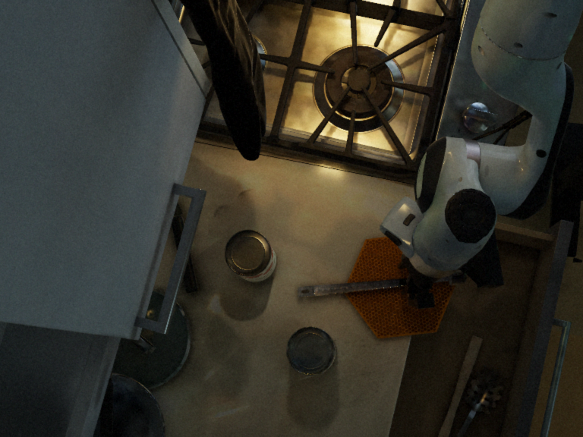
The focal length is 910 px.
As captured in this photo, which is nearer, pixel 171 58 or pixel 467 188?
pixel 171 58

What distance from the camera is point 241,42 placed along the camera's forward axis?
3.661ft

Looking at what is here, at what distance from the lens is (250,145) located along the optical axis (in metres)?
1.15

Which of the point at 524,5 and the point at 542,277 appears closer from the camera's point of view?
the point at 524,5

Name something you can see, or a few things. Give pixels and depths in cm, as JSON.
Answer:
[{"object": "metal kitchen utensil", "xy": [376, 284], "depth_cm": 153.5}, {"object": "range knob", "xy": [480, 118], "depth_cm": 154.0}, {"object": "silver pasta server", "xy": [495, 396], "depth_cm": 166.9}]

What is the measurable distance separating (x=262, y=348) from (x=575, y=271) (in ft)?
3.89

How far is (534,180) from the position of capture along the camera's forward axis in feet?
4.09

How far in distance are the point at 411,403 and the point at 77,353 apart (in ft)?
2.79

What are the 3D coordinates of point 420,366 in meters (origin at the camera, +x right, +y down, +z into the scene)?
(0.240, 0.277, 1.704)

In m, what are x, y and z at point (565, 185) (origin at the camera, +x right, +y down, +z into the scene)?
(0.663, -0.080, 2.217)

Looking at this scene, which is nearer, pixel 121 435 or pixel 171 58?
pixel 171 58

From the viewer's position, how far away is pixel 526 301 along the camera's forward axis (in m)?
1.71

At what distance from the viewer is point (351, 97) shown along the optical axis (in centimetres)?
159.6

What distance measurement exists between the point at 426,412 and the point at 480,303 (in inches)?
8.98

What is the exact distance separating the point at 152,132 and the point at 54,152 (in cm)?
24.7

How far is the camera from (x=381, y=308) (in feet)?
5.04

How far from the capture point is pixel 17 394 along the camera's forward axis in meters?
1.01

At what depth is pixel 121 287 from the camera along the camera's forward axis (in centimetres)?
93.2
